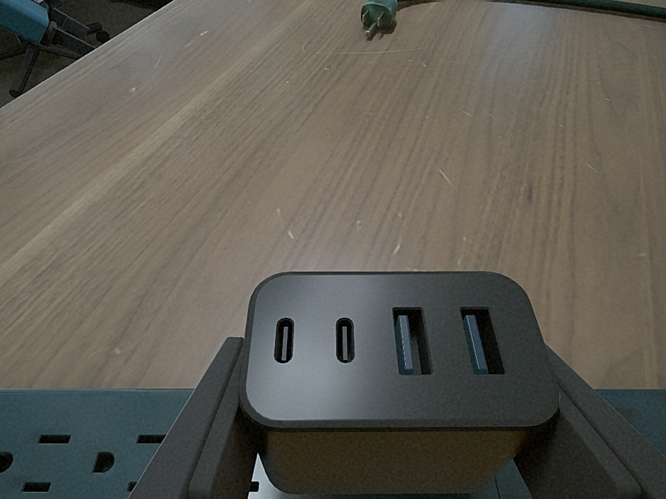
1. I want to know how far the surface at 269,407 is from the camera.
2.9 inches
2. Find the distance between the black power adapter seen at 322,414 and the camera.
2.9 inches
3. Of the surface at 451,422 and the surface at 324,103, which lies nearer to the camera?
the surface at 451,422
